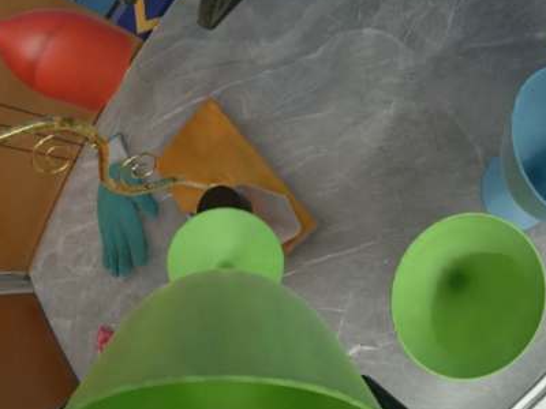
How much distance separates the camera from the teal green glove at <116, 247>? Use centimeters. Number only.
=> 47.5
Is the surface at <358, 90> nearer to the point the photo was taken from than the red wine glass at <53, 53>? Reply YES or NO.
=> NO.
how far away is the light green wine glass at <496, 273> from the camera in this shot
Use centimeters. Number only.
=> 20.3
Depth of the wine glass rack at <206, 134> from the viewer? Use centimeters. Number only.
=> 41.3
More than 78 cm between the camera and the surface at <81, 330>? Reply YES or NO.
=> NO.
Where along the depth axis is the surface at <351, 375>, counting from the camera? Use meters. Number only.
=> 0.063
